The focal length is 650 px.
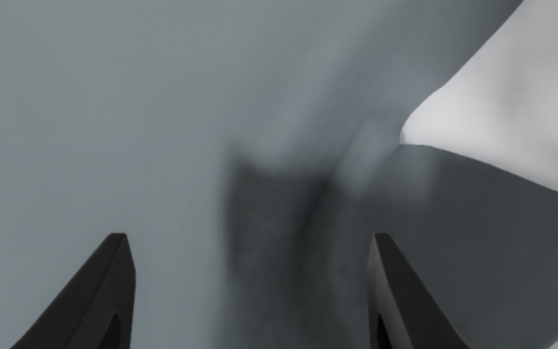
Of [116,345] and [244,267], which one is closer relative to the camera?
[116,345]

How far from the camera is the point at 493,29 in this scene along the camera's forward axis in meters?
0.168

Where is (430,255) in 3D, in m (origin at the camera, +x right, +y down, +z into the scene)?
(0.043, 0.023, 0.184)

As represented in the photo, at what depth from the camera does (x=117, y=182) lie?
18.1cm

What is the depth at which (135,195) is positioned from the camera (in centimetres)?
18.2

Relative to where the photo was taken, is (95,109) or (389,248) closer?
(389,248)

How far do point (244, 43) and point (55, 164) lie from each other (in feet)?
0.206

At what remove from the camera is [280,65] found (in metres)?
0.166

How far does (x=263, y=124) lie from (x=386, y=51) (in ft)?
0.121

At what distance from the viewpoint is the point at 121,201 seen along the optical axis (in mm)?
182

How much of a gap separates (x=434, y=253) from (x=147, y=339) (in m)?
0.088

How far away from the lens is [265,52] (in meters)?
0.169

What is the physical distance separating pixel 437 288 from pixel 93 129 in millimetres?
107

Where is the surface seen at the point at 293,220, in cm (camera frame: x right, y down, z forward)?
(0.4, 1.3, 17.8)

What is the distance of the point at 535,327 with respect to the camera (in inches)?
7.31

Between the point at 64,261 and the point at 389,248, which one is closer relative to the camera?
the point at 389,248

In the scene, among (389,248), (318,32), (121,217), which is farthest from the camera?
(121,217)

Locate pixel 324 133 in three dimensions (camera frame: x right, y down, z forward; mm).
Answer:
(12, -11, 170)

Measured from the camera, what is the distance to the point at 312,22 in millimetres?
164

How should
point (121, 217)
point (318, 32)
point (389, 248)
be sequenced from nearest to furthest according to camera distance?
1. point (389, 248)
2. point (318, 32)
3. point (121, 217)

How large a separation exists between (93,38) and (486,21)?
0.103 m

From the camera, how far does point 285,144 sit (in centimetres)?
16.4
